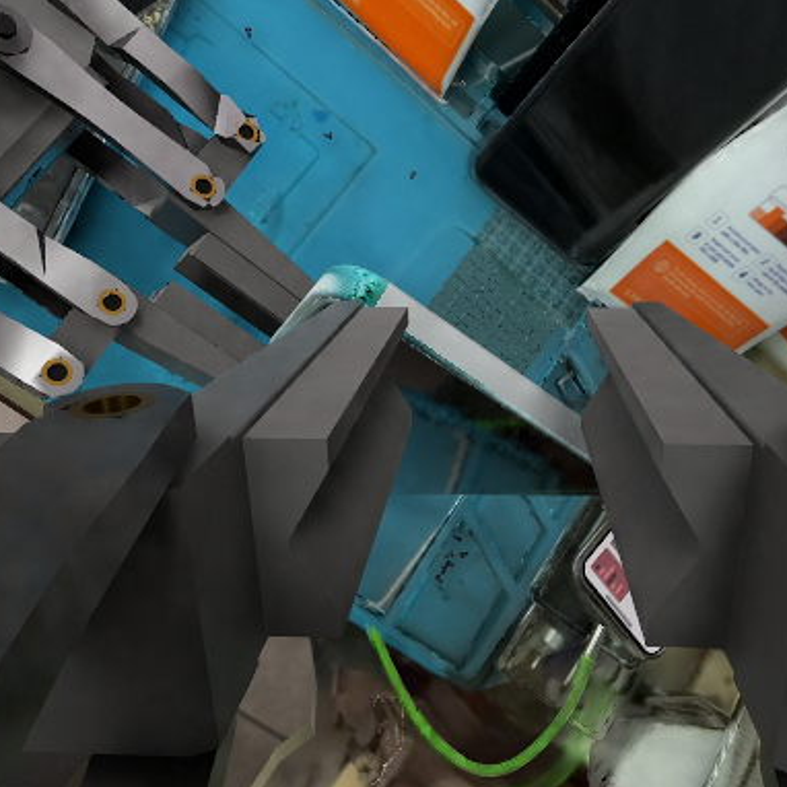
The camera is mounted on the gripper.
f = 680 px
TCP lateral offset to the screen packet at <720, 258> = Right by 9.8cm
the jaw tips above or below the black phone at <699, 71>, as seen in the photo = Below
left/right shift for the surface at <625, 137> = Right by 5.3cm
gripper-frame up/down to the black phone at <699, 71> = Up by 6.6cm
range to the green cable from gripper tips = 22.2cm
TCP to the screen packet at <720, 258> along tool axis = 19.9cm
